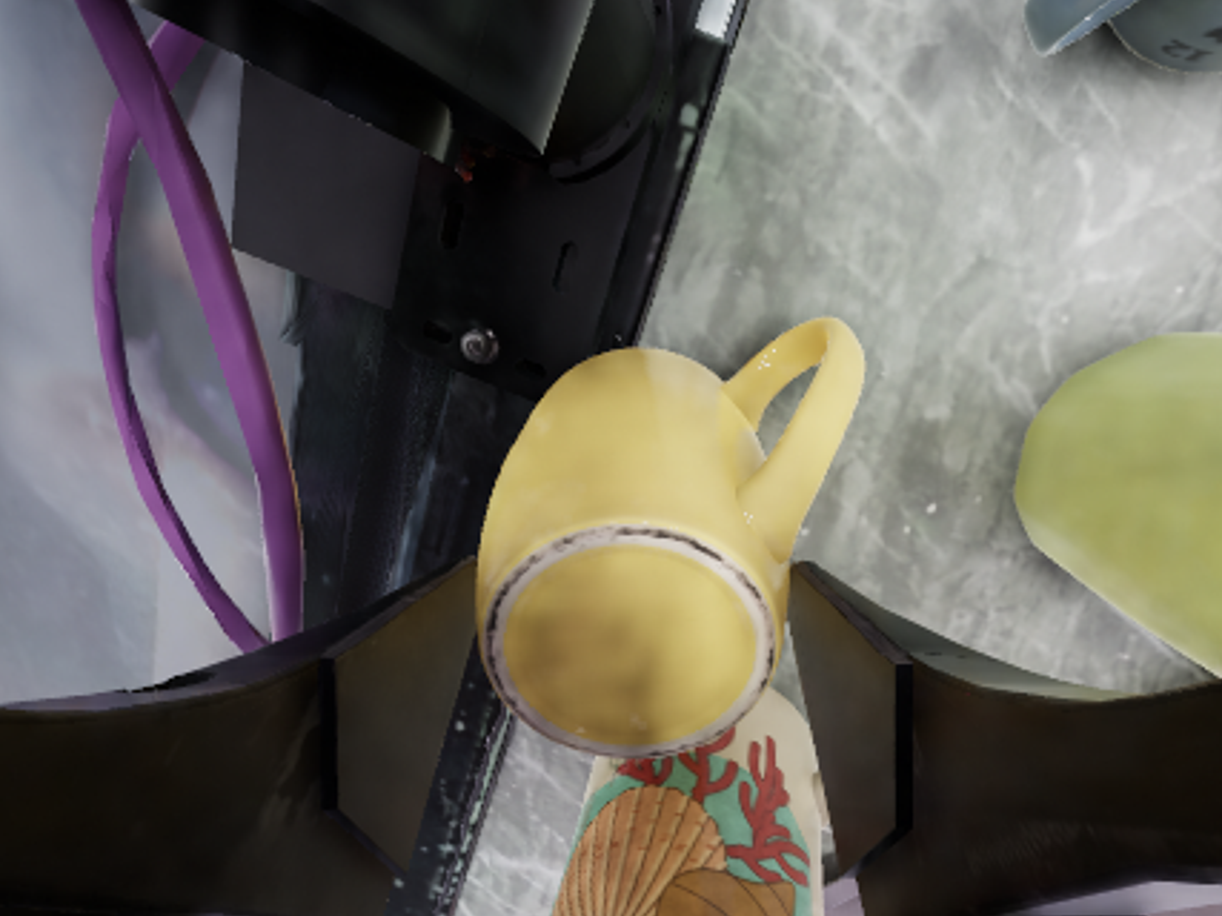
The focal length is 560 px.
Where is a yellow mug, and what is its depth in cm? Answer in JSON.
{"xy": [588, 599], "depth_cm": 10.2}
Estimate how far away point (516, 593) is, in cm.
9.9
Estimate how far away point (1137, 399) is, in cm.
14.2
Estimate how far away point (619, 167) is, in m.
0.167
